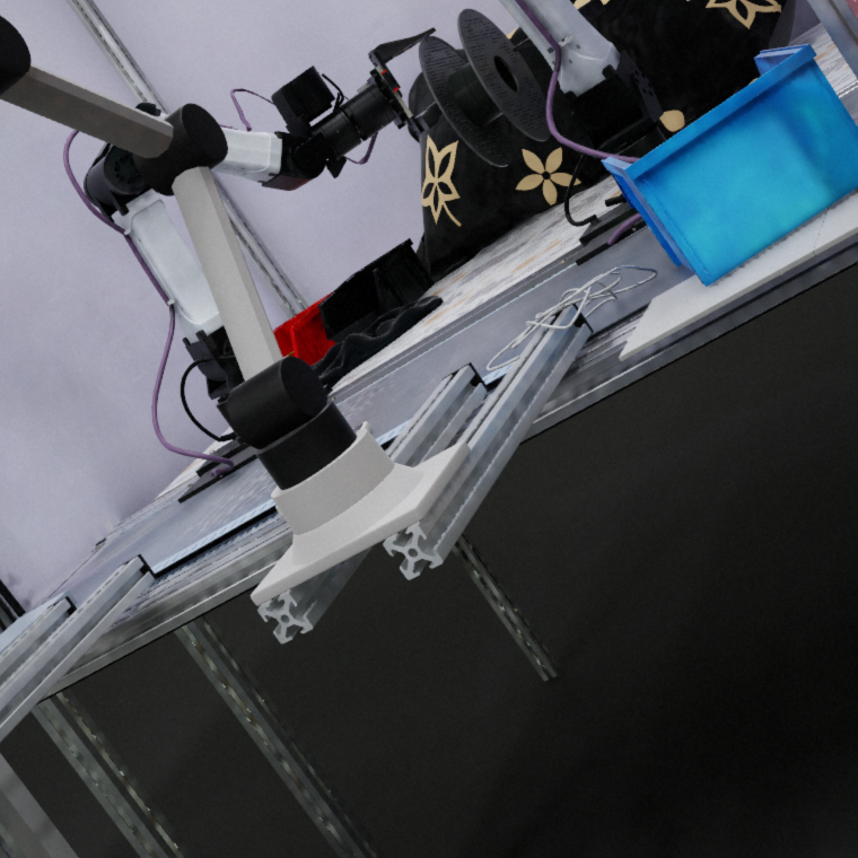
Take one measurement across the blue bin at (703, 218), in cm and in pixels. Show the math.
Actual size ≈ 11.2 cm
Opposite edges: (710, 110), (790, 231)
Apparent size = √((790 − 710)² + (231 − 110)²) = 145 px
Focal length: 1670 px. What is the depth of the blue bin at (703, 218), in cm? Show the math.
Depth = focal length × actual size / apparent size = 1670 × 11.2 / 145 = 129.0 cm
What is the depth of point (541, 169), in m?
2.420
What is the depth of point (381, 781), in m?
3.136
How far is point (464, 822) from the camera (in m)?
2.731
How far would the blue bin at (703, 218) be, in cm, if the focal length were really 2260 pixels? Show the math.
Depth = focal length × actual size / apparent size = 2260 × 11.2 / 145 = 174.6 cm
